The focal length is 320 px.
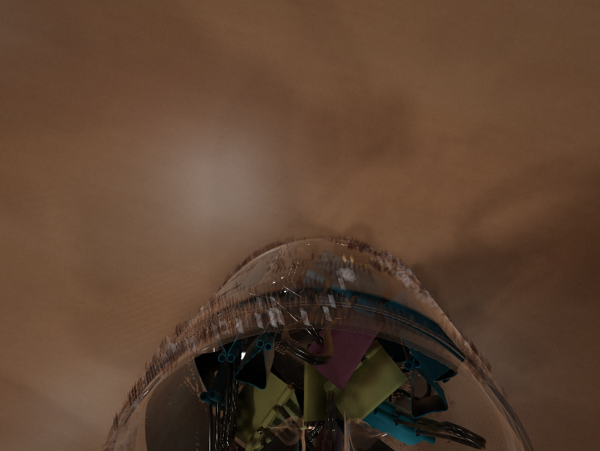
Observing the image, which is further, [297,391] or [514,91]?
[297,391]

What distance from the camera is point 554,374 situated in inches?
5.11

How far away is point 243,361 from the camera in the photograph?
0.12m

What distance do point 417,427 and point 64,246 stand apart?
151 mm

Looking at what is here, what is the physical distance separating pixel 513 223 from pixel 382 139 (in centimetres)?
6.1

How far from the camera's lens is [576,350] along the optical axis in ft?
0.42

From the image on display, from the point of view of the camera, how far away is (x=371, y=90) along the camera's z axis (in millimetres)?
118

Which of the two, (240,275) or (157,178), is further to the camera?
(157,178)

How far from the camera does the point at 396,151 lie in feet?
0.40

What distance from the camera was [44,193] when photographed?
0.14m

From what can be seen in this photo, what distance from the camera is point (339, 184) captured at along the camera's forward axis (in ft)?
0.41

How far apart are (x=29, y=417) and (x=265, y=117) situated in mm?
172

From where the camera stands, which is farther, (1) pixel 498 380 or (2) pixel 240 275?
(1) pixel 498 380

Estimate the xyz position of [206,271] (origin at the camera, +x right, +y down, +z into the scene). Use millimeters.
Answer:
(-38, 19, 137)

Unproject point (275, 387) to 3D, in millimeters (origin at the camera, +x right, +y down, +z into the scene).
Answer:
(-9, 62, 126)

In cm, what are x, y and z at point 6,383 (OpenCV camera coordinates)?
(-13.1, 7.1, 15.5)

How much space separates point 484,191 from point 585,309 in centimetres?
6.4

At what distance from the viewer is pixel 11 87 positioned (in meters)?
0.13

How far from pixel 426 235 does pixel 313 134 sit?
5.9cm

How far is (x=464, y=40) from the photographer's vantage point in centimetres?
11.2

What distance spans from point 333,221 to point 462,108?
0.210 feet
